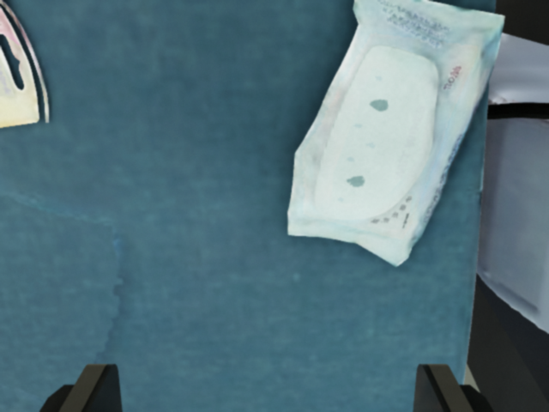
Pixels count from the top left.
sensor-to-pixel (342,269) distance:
47.3cm
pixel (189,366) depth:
52.3cm
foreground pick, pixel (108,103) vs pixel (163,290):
pixel (108,103)
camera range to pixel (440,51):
36.4cm
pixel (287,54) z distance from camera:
39.9cm
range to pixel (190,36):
39.6cm
